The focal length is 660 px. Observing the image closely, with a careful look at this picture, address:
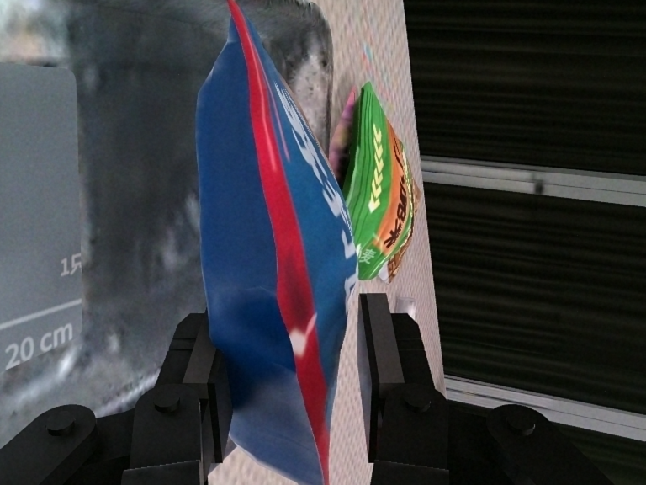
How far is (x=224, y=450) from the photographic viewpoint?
0.144 meters

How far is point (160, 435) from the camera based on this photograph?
11.8 centimetres

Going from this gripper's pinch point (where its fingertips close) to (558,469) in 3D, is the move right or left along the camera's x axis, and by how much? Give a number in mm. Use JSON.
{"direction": "right", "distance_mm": 46}

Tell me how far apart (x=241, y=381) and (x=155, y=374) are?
0.338 feet

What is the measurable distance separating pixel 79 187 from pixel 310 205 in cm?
8.3

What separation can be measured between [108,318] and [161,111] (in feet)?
0.228

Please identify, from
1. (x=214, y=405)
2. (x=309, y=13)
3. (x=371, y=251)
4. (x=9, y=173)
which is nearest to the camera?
(x=214, y=405)

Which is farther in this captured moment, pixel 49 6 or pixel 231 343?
pixel 49 6

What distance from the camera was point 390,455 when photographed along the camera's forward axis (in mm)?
114

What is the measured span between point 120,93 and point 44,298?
0.212ft

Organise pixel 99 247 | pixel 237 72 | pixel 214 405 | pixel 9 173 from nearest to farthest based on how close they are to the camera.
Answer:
pixel 237 72 → pixel 214 405 → pixel 9 173 → pixel 99 247

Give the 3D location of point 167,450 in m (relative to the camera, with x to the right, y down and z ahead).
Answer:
(-0.027, 0.036, 0.115)

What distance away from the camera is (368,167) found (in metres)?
0.381

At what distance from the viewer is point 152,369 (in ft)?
0.770

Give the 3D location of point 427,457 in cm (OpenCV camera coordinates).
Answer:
(1.8, 3.7, 11.3)

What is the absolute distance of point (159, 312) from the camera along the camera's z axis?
23.3cm

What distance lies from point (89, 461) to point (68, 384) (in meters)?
0.082

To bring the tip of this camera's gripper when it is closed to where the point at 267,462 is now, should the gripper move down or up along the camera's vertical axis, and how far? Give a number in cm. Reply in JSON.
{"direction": "down", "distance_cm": 3.1}

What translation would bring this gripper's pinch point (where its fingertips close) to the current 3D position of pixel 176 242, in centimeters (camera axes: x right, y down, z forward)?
(-4.7, -2.4, 7.2)

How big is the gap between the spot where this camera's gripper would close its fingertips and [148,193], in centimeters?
8.4

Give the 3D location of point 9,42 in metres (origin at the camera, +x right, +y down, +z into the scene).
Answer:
(-0.075, -0.047, 0.156)

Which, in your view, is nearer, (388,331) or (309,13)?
(388,331)

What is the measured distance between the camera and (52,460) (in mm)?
113

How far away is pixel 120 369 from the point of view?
0.217 m

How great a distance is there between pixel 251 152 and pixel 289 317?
3.1cm

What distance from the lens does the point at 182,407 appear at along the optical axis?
124 millimetres

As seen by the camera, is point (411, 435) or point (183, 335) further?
point (183, 335)
